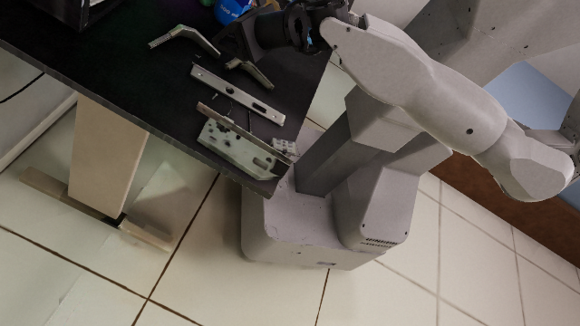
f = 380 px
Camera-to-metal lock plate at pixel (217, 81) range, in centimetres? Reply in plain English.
About 67.3 cm from the camera.

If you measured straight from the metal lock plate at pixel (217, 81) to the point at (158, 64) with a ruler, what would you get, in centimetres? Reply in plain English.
Around 10.2 cm, point to point.

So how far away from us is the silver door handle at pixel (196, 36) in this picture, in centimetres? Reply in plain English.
Approximately 69.7 cm.

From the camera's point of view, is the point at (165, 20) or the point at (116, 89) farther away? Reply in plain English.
I'd go with the point at (165, 20).

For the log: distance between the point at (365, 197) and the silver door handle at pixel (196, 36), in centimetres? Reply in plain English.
roughly 76.9 cm

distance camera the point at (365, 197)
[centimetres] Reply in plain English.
Close to 124.4 cm.

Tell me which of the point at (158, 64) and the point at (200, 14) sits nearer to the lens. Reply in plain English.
The point at (158, 64), by the look of it.

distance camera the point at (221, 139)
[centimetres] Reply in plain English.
Looks like 59.8 cm.

